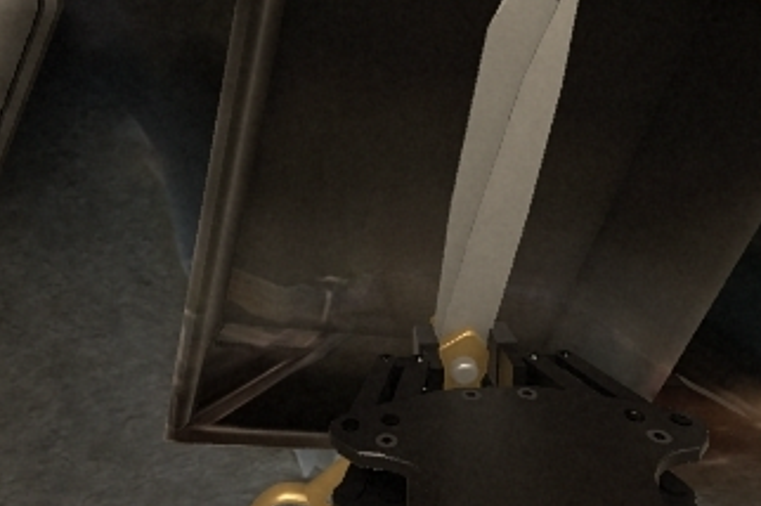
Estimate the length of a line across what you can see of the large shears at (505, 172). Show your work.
True span ≈ 2.5 cm
Edge pixels: (458, 163), (536, 179)
Apparent span = sqrt((536 - 458)^2 + (179 - 163)^2) = 80 px
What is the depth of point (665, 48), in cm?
36.1
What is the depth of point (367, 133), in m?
0.36
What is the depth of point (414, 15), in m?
0.33
